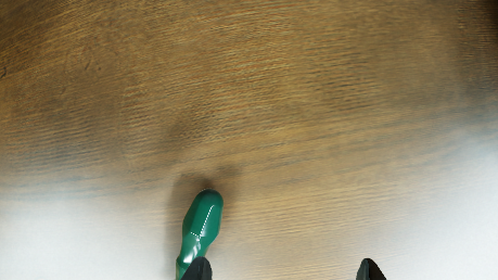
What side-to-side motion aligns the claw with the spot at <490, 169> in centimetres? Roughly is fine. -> right by 13 centimeters
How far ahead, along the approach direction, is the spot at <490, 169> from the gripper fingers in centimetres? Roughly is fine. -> roughly 8 centimeters
